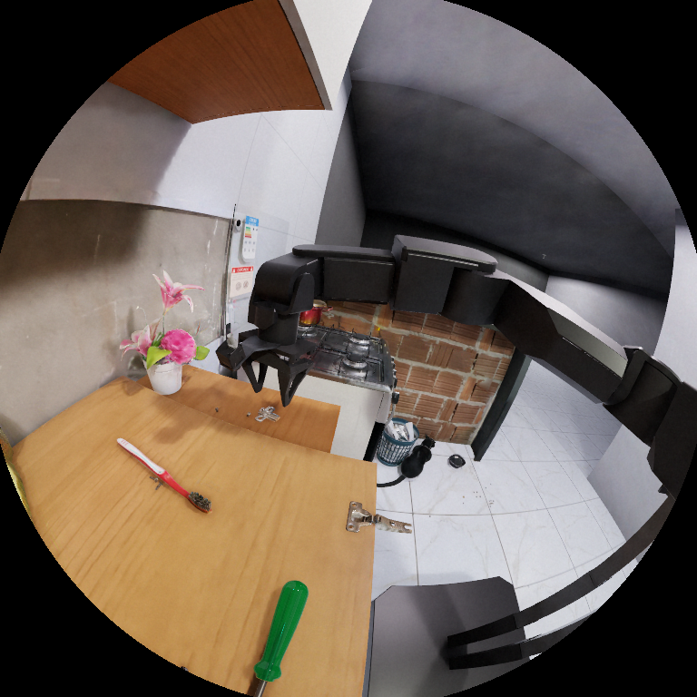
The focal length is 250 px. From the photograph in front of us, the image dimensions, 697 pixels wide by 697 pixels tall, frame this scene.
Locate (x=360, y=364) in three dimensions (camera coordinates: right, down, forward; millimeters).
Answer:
(39, 51, 796)

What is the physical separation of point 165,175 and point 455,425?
6.949ft

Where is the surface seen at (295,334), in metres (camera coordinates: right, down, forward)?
(-0.074, -0.020, 0.340)

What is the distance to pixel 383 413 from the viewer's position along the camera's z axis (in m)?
0.750

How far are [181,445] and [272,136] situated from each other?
962mm

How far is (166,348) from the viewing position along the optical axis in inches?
13.82

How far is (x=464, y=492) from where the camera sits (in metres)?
1.337

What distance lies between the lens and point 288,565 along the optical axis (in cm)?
16.8

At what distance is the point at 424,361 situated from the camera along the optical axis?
162.3 cm

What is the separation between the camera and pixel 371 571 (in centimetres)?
17.6

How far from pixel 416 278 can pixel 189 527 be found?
409 mm

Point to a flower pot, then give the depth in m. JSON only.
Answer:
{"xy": [179, 344], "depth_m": 0.372}

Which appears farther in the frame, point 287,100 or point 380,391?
point 380,391

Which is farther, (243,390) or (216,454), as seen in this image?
(243,390)

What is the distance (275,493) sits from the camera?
0.822 ft

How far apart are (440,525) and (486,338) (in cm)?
123.2

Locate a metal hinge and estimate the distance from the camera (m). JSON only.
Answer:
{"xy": [385, 525], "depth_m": 0.234}

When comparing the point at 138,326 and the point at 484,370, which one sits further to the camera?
the point at 484,370

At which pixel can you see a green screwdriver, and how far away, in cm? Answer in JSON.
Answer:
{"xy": [282, 617], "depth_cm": 10.5}

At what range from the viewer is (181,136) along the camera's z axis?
300 millimetres
